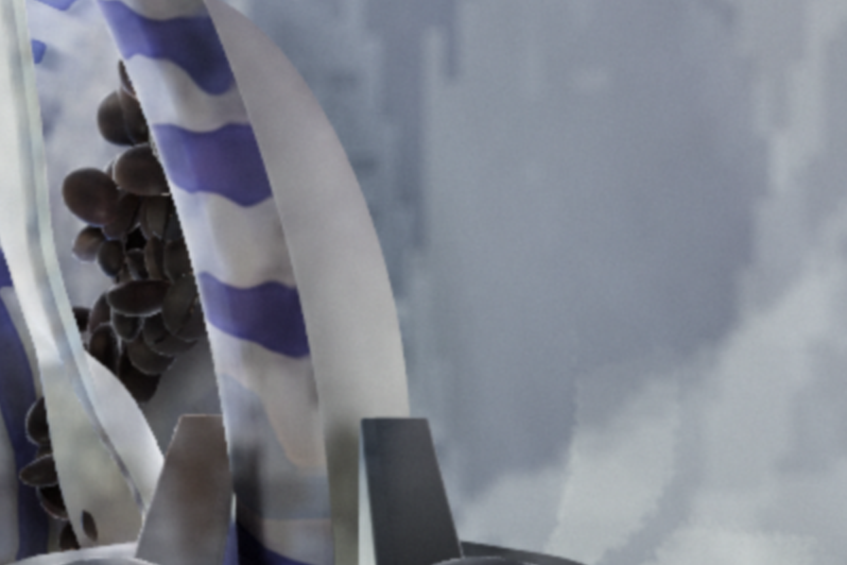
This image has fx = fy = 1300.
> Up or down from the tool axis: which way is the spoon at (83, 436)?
down
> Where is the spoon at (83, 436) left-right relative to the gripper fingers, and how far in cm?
left 3.4 cm
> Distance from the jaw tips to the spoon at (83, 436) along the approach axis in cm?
6.5 cm
